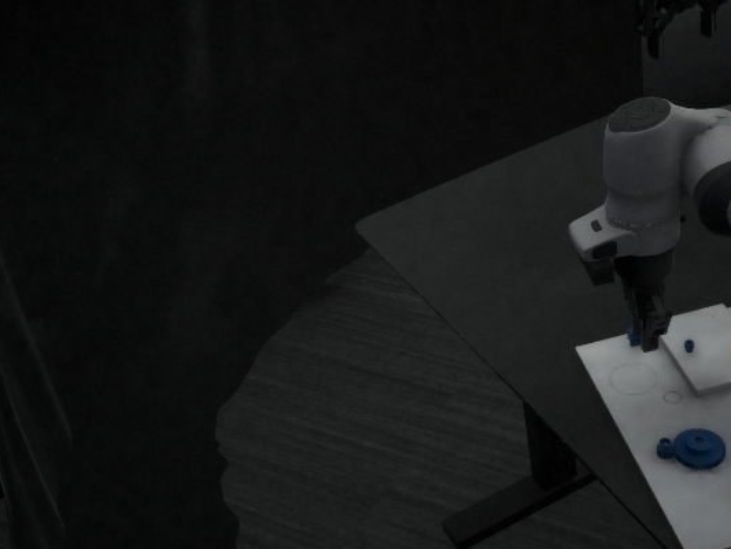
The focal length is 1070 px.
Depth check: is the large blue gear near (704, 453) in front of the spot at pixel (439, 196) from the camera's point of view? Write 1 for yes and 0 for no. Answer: 1
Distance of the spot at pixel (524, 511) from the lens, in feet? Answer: The spot at pixel (524, 511) sits about 7.3 feet away.
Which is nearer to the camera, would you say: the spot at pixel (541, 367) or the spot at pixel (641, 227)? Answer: The spot at pixel (641, 227) sits closer.
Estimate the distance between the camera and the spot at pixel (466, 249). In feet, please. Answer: 5.8 feet or so.
